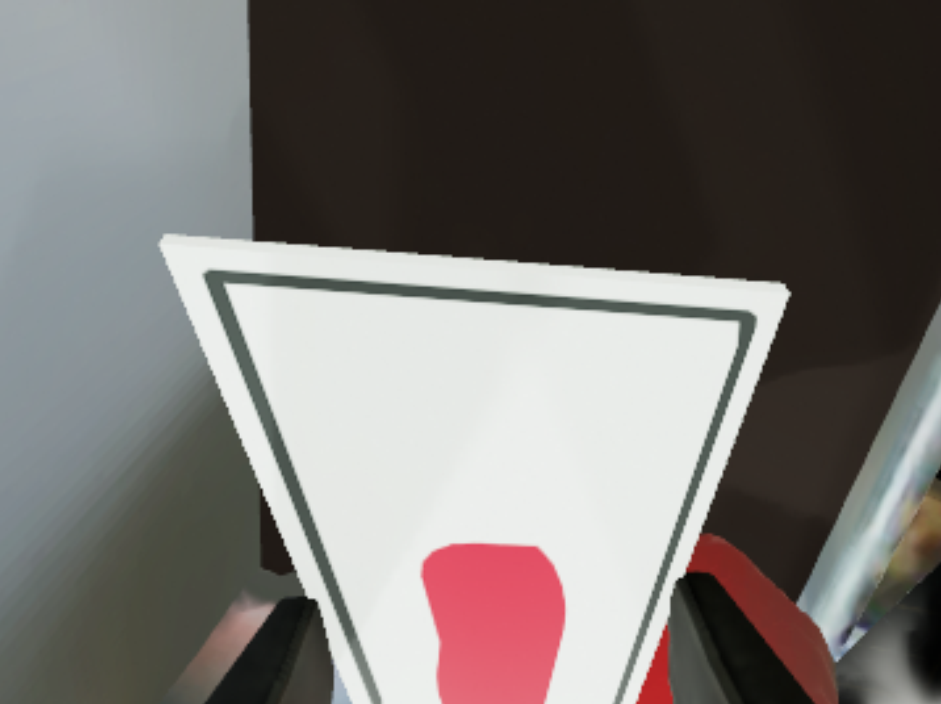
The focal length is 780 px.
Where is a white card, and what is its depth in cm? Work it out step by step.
Position in the image: (469, 495)
Endpoints: (223, 397), (685, 571)
Size in pixels = sqrt((685 - 223)^2 + (571 - 397)^2) = 494 px
True size: about 5.6 cm
Depth = focal length * true size / size in pixels = 780 * 5.6 / 494 = 8.8 cm
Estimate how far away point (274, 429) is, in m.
0.078
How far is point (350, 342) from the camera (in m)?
0.072
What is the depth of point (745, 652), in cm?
7.9
